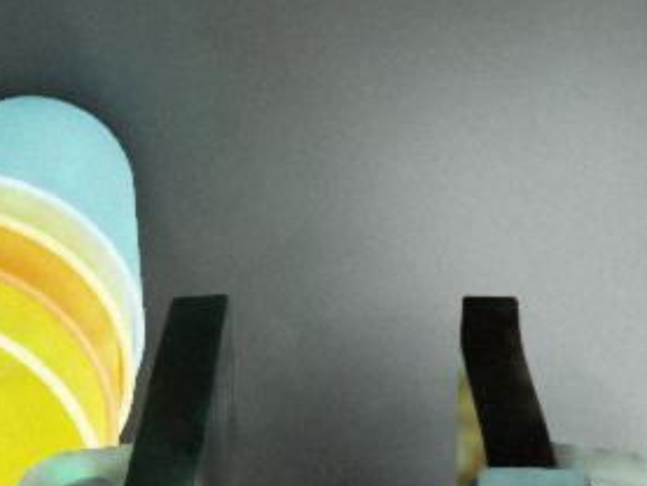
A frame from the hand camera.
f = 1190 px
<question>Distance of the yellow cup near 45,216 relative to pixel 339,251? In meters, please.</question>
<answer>0.126 meters</answer>
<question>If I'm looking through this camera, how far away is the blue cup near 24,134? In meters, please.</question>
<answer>It's about 0.298 meters away.</answer>
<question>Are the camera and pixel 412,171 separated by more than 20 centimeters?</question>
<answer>Yes</answer>
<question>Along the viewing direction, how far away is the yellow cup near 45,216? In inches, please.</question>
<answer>Estimated at 10.2 inches.</answer>
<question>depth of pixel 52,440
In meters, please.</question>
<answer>About 0.277 meters from the camera.</answer>
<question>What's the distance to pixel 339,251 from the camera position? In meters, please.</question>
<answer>0.366 meters.</answer>
